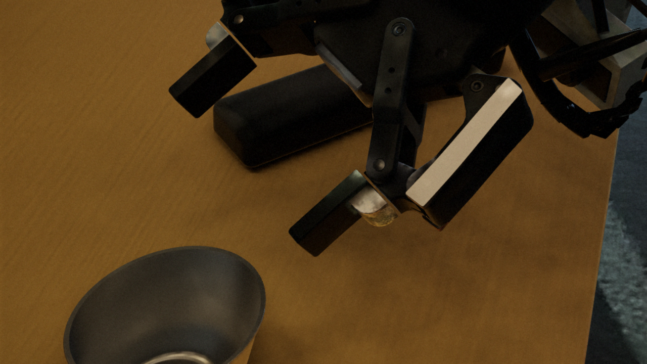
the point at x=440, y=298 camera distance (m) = 0.53
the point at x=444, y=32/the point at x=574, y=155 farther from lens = point at x=574, y=155
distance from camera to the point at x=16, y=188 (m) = 0.57
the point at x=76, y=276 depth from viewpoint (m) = 0.52
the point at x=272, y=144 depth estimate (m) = 0.58
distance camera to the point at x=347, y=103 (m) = 0.60
